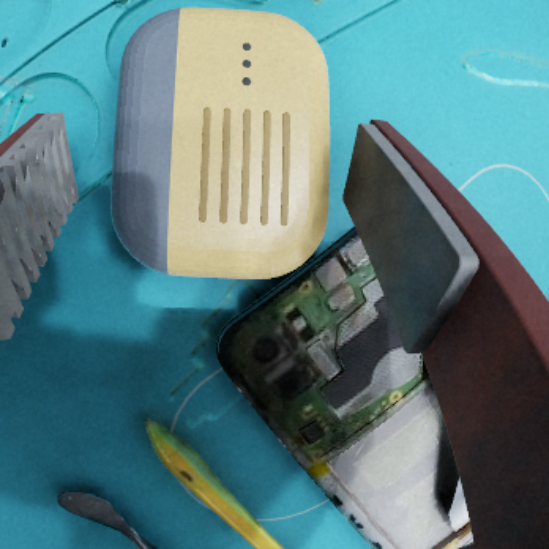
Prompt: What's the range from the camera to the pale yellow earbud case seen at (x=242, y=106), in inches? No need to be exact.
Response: 3 inches

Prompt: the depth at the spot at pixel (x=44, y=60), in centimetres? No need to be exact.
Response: 8 centimetres

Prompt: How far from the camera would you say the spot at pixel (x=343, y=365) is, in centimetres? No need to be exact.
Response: 10 centimetres

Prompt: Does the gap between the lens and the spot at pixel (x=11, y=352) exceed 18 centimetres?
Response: no

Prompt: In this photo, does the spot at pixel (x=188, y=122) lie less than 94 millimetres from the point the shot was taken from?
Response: yes

